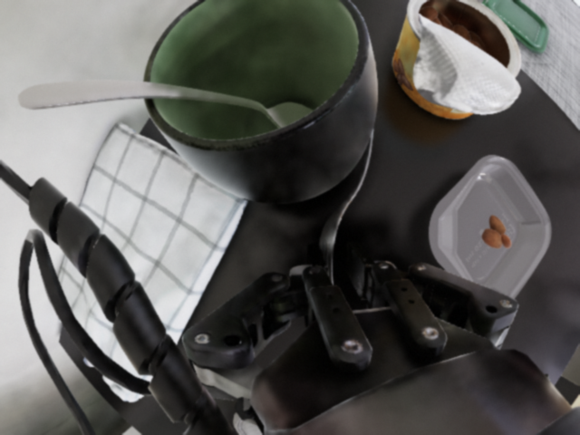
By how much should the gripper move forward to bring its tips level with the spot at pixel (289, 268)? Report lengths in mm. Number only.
9
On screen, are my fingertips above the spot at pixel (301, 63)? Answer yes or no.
No.
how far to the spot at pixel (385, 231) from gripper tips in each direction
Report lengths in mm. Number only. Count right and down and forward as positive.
38, -15, 6
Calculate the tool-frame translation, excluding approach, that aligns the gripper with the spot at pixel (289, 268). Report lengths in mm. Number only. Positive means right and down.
-28, 12
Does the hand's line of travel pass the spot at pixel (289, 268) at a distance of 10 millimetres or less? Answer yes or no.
No.
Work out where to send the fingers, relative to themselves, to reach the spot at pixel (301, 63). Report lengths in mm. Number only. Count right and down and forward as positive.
-20, -128, 19
